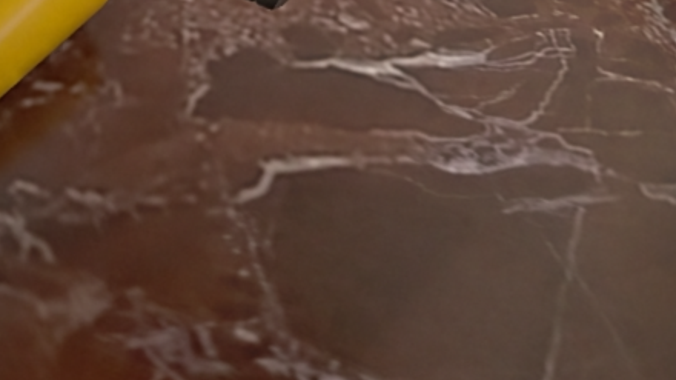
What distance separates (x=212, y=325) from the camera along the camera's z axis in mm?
421

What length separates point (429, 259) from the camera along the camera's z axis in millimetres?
454

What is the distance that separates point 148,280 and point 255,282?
24 millimetres

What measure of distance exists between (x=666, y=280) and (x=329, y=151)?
8.6 cm

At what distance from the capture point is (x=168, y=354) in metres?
0.411

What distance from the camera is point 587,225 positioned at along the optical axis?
0.476 m

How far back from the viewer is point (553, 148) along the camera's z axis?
0.500 metres

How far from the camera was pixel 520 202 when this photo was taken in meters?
0.478

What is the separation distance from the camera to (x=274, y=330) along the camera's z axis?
1.391 feet

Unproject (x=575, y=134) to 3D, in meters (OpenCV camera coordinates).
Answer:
(0.061, -0.014, 0.507)

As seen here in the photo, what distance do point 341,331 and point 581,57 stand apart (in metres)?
0.144

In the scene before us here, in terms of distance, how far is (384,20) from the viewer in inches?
21.07

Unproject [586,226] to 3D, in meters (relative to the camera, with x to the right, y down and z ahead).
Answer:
(0.060, 0.009, 0.475)

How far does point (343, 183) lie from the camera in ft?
1.547

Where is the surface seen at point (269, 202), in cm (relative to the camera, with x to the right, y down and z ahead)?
(-1.6, 0.3, 46.0)

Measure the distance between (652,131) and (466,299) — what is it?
96 mm
